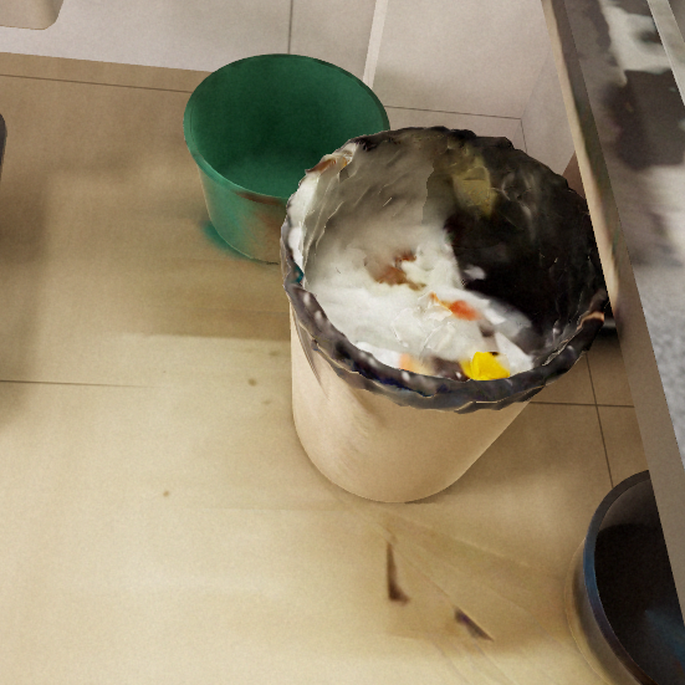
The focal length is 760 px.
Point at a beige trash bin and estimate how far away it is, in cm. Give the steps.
Pixel: (468, 246)
Endpoints: (432, 126), (461, 474)
Size in pixels = sqrt((461 - 432)**2 + (474 - 126)**2) = 349 px
Actual size ~ 52.0 cm
Distance = focal length * actual size / size in pixels = 760 * 52.0 / 349 = 113.2 cm
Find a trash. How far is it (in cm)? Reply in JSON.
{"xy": [432, 303], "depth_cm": 110.7}
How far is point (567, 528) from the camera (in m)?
1.31
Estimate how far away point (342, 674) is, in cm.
113.8
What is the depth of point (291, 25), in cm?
171.8
